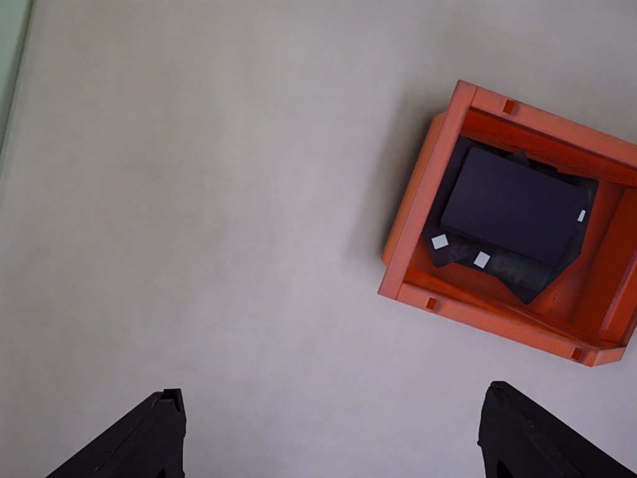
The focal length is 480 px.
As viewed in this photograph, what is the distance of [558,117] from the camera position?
0.851ft

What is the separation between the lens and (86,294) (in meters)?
0.35

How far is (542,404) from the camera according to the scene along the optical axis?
1.198ft

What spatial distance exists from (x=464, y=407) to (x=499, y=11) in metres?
0.28

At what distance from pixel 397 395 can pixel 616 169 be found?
21.2 centimetres

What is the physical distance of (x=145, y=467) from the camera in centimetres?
7.6

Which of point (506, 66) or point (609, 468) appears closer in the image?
point (609, 468)

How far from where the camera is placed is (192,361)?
14.11 inches

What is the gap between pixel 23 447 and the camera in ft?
1.21

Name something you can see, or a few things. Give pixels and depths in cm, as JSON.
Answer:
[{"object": "dark navy card", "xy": [480, 196], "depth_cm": 32.2}]

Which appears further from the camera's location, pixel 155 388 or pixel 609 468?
pixel 155 388

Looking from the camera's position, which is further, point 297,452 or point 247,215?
point 297,452

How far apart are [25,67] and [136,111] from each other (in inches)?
3.10

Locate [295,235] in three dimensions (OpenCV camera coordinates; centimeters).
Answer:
(-1.7, -0.2, 34.5)

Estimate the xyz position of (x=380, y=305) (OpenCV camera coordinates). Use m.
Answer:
(0.045, 0.048, 0.353)

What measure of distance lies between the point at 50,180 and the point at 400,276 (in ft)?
0.82

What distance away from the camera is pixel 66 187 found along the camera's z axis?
1.112ft

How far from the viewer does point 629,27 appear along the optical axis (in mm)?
326
